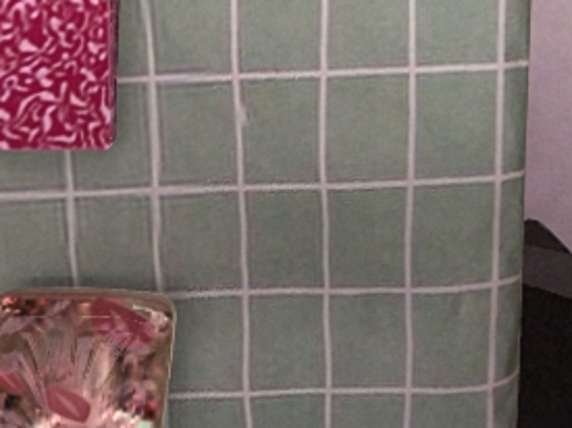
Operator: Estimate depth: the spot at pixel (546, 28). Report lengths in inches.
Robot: ~38.1in
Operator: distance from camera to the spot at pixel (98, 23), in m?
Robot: ~0.328m
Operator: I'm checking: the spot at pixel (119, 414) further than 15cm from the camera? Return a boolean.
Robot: true
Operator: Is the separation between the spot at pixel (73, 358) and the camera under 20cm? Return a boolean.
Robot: false
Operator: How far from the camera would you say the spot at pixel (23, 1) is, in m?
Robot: ~0.323m
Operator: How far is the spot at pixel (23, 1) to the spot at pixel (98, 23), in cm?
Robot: ~3.2cm
